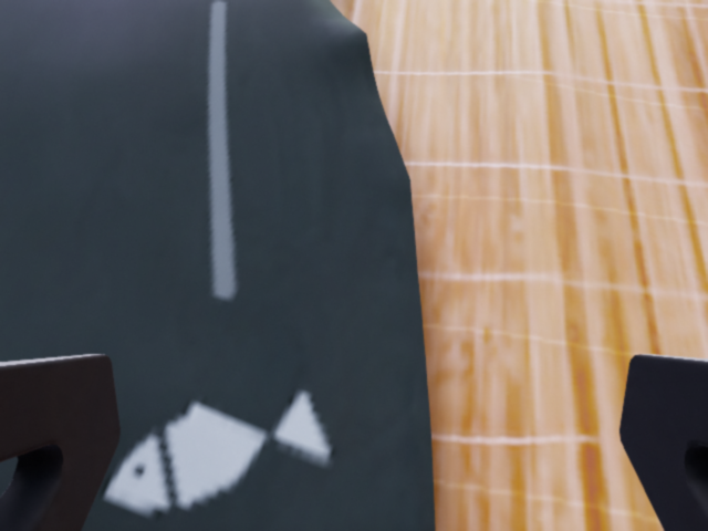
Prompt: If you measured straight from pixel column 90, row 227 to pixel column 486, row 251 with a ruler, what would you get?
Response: 14.0 centimetres

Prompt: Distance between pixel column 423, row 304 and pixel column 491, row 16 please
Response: 15.0 centimetres

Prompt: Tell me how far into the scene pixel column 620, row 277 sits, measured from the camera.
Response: 17.8 centimetres

